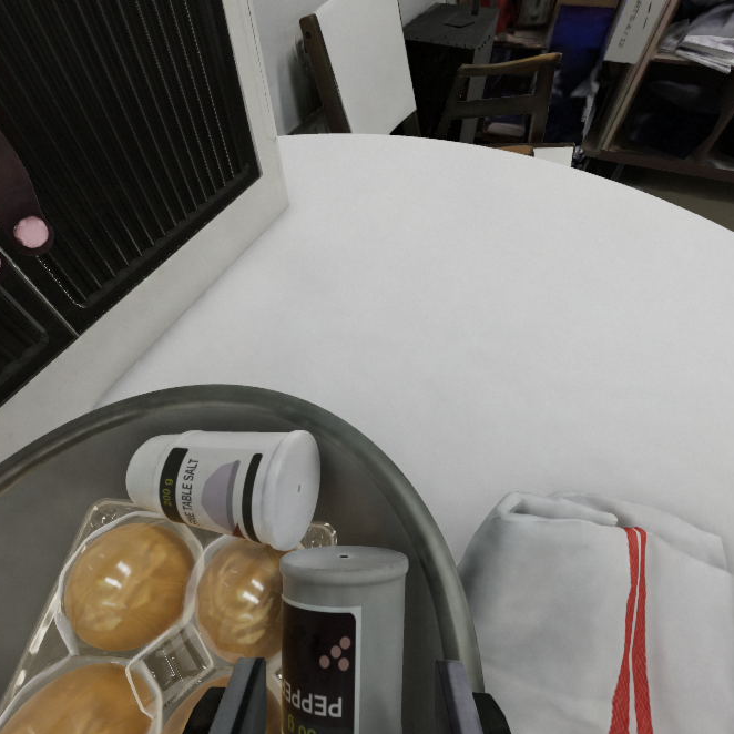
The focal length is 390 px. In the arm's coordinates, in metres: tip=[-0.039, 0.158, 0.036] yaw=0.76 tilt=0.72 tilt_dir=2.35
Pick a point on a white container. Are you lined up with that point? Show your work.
White container: at (230, 500)
Where the gripper would land if lowered straight down: (349, 684)
Gap right in the picture ≈ -0.042 m
Gap up in the picture ≈ 0.050 m
Picture right, in the arm's axes = (cos(yaw), sin(yaw)) = (cos(0.76), sin(0.76)) = (0.725, 0.689)
Picture up, in the arm's axes = (-sin(yaw), cos(yaw)) = (-0.689, 0.725)
Move = gap right * picture right + gap up * picture up = -0.042 * (0.725, 0.689) + 0.050 * (-0.689, 0.725) = (-0.065, 0.007) m
Target = tip + move = (-0.039, 0.158) + (-0.065, 0.007) = (-0.104, 0.165) m
Distance to move = sqrt((-0.065)^2 + 0.007^2) = 0.065 m
Lined up (within 0.02 m)? 0.065 >= 0.02, so no
